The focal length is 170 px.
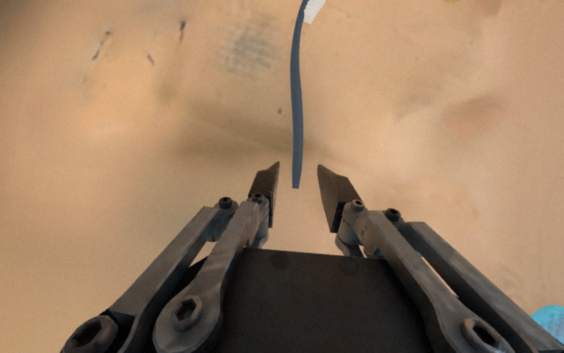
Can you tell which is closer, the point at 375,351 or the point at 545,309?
the point at 375,351

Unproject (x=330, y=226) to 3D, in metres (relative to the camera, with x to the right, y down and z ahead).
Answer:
(0.026, 0.027, 0.089)

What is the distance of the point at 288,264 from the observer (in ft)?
0.15

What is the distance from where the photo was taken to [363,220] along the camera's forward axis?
0.06 m

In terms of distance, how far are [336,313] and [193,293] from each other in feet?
0.10

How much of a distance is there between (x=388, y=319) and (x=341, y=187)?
6.0cm

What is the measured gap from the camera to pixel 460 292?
40 millimetres

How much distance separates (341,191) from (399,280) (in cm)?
4.6

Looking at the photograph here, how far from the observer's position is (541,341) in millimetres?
30

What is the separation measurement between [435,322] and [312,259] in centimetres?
2.7

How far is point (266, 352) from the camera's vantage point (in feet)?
0.10

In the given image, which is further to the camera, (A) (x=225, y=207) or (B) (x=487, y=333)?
(A) (x=225, y=207)

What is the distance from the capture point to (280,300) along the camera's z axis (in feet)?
0.13

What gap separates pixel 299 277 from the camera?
0.144 feet

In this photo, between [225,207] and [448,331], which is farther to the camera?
[225,207]

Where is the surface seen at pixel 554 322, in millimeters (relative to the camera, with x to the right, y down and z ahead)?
(195, 105, 120)

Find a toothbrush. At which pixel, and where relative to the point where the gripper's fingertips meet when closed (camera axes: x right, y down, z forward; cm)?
(297, 108), offset (-0.1, -4.6, -0.2)

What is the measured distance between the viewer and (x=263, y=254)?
49mm
